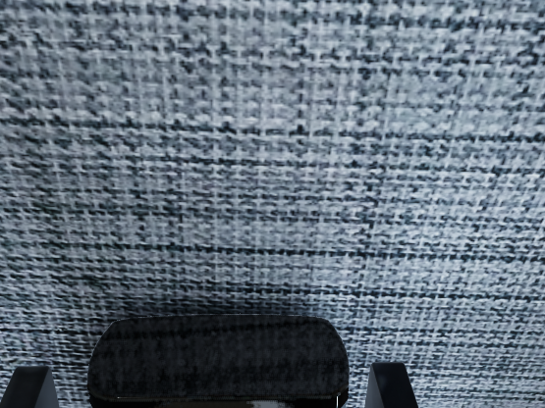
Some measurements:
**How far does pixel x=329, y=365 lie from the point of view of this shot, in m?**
0.12 metres.

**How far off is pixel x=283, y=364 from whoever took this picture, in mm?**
122 millimetres.

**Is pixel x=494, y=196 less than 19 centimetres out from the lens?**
Yes.

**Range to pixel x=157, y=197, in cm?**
12 centimetres.

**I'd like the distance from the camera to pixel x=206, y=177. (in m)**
0.12 metres.

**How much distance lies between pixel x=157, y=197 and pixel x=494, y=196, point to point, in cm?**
7 centimetres.

